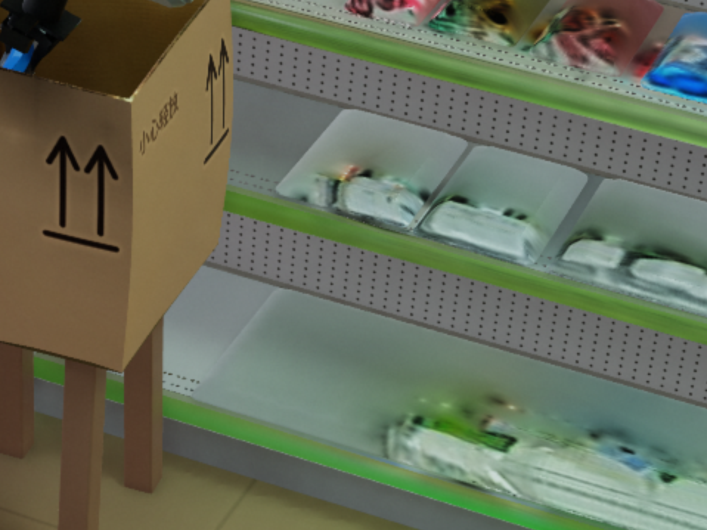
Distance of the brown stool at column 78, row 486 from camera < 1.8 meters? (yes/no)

No

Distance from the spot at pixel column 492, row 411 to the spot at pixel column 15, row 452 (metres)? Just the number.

0.80

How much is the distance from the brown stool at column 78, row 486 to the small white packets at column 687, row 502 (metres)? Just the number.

0.94

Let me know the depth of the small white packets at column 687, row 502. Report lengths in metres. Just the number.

3.77

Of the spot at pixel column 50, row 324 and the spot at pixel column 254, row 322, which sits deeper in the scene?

spot at pixel column 254, row 322

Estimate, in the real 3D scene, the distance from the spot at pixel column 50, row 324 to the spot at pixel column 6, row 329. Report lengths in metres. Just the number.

0.08

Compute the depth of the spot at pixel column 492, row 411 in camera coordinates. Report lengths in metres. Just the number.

3.93

